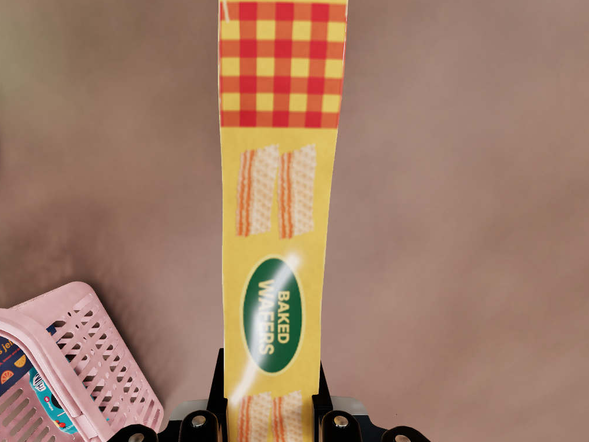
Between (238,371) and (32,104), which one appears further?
(32,104)

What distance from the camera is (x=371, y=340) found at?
1.521 ft

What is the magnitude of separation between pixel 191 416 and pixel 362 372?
42.2cm

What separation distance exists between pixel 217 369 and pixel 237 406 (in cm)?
1.9

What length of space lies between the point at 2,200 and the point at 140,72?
0.774ft

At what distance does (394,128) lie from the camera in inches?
16.19

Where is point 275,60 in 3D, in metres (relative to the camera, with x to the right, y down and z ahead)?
(-0.006, -0.044, 0.095)

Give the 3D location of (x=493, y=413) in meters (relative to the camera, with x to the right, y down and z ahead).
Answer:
(0.292, 0.285, 0.502)

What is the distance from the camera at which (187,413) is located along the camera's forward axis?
0.109 m

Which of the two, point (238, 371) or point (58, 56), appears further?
point (58, 56)

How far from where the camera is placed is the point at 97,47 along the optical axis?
0.367 metres

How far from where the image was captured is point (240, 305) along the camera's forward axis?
10.8 cm

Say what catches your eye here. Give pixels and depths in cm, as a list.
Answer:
- pink basket (26, 326): 27.2 cm

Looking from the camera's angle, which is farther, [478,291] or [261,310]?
[478,291]

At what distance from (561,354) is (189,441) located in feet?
1.902

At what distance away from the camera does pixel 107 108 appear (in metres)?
0.379

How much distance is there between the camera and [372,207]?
0.428 meters

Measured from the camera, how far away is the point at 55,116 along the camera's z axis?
1.233 feet
